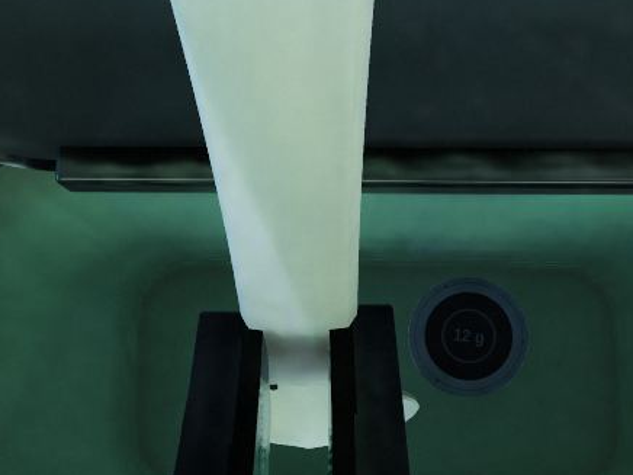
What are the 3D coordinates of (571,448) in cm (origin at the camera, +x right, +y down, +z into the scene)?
(11.7, 9.7, 40.9)

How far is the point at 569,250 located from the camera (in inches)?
14.74

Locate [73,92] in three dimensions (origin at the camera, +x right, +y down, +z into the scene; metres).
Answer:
(-0.055, -0.033, 0.202)

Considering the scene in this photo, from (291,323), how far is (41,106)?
133 millimetres

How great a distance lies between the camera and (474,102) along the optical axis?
203 mm

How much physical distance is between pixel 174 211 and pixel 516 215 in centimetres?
11.9

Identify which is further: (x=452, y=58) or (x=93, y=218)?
(x=93, y=218)

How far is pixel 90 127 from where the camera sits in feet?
0.697

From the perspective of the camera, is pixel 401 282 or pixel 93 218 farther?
pixel 401 282

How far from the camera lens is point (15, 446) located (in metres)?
0.269

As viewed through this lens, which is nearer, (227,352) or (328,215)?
(328,215)

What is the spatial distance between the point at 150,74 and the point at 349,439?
13.0cm

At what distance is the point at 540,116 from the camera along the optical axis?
0.679ft

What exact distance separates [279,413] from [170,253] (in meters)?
0.229

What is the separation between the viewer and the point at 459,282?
0.380 meters

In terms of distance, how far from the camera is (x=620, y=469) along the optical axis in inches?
15.25

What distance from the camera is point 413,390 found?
41.4 cm
